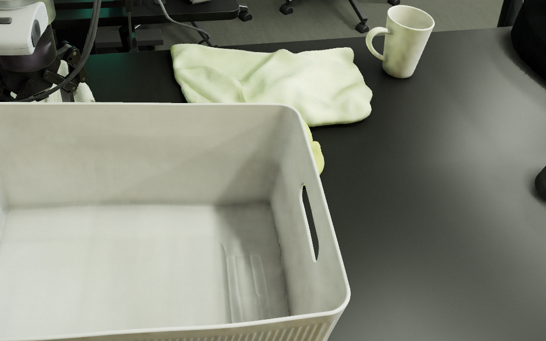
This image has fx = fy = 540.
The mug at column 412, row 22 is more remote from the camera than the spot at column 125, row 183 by 306 mm.
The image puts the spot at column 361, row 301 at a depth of 675 mm.
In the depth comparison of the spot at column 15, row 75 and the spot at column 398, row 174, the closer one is the spot at column 15, row 75.
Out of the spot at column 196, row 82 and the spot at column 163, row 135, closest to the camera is the spot at column 163, row 135.
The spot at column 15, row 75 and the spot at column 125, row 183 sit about 192 mm from each other.
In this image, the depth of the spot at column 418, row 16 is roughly 1001 mm.
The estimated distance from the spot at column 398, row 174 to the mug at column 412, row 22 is 335 mm.
